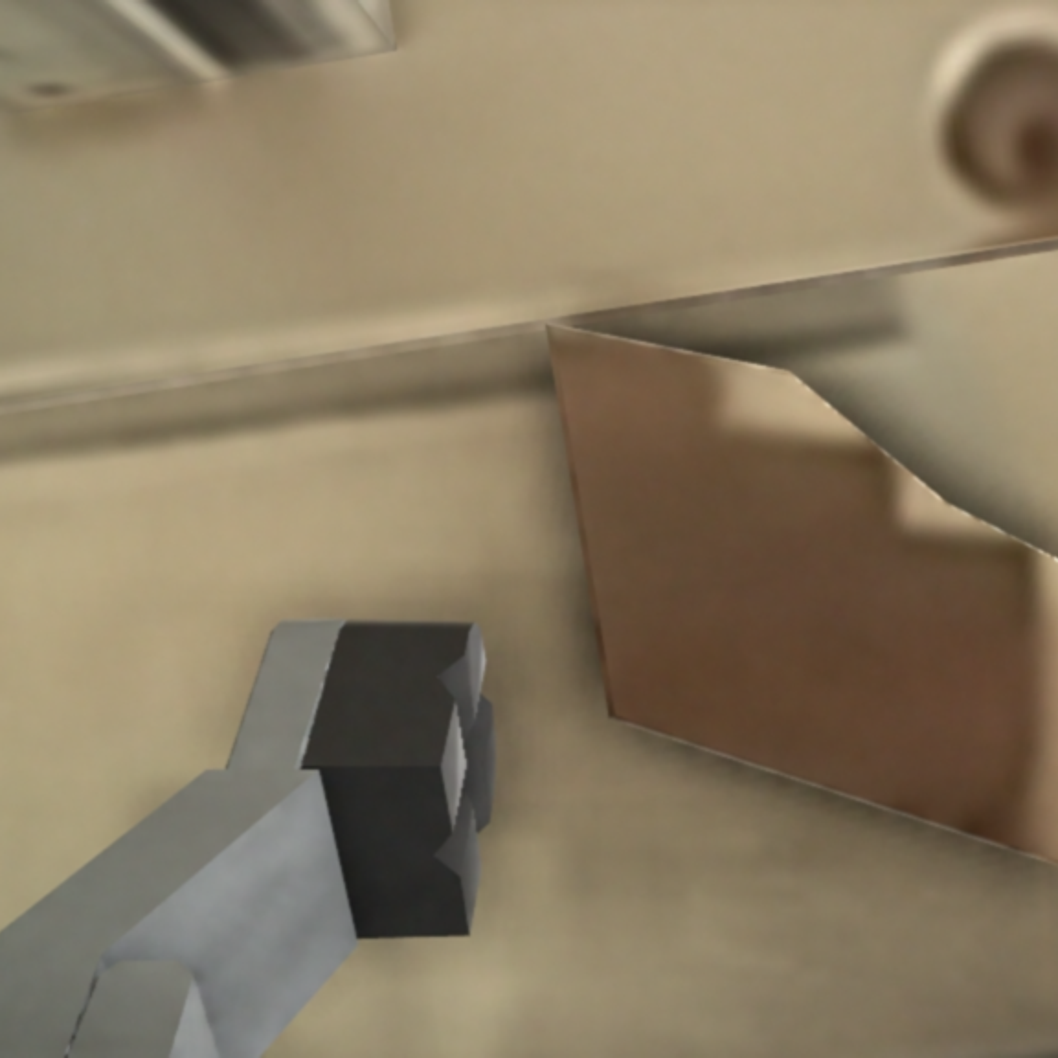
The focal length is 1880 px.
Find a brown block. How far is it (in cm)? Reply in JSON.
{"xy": [742, 641], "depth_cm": 14.7}
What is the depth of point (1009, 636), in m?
0.147
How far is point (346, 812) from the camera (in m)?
0.128
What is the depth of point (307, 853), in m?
0.127
